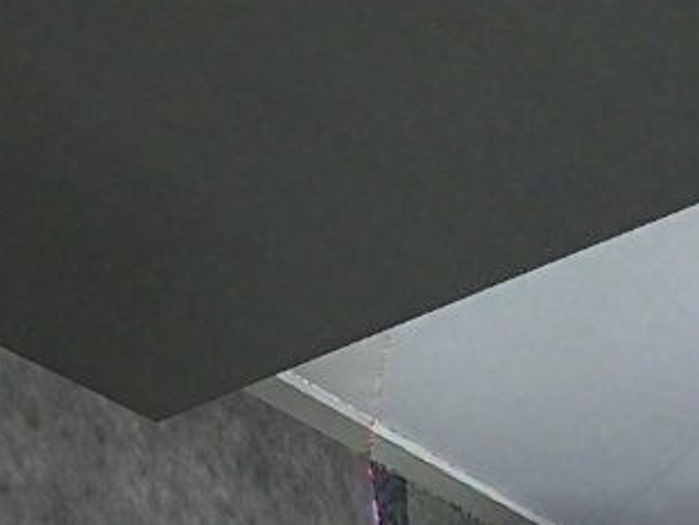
[request] Not the pixel distance, the real one: how far is pixel (587,48) from pixel (297,374), in feet? Number only.
[reply] 2.4
[request] camera to pixel (587,48) distance pls
Report lengths in feet. Number only.
[reply] 4.1
[request] What distance separates pixel (148,213) from the camera, in feet? Number only.
[reply] 4.6
[request] Can you tell how far pixel (297,374) is from the camera, in feet? Number only.
[reply] 6.2
[request] Could you estimate how far pixel (627,225) is from the camera, in feet? Number only.
[reply] 4.9
[request] What depth would a depth sensor at the camera report for pixel (139,96), in feet? Number only.
[reply] 4.2
